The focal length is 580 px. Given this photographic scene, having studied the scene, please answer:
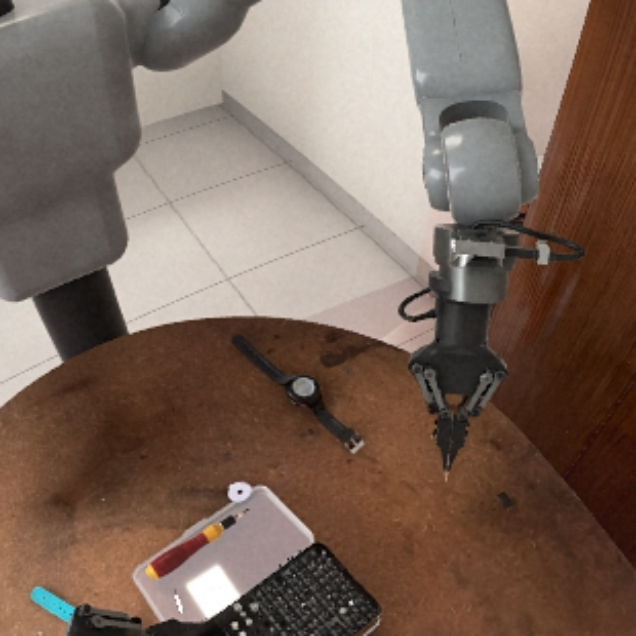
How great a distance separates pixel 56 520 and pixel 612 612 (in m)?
0.595

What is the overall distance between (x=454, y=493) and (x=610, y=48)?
2.340 ft

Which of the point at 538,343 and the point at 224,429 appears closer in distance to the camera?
the point at 224,429

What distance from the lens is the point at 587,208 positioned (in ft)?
3.110

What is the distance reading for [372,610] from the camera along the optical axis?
0.463 m

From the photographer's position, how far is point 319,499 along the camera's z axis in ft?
1.914

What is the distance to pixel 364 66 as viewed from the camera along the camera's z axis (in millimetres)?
2002

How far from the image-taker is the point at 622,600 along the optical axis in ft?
1.627

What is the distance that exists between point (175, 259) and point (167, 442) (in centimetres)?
176.2

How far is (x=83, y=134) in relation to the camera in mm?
619

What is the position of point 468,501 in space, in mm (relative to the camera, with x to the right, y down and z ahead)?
(159, 193, 581)

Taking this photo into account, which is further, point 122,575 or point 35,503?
point 35,503

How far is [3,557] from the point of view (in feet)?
1.724

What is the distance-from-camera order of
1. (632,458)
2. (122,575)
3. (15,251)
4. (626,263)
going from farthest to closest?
(632,458)
(626,263)
(15,251)
(122,575)

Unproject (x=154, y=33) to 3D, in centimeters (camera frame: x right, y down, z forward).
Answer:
(-19.1, -33.1, 60.8)

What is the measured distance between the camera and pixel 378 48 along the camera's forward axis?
1.886 metres

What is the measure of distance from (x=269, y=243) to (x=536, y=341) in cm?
138.5
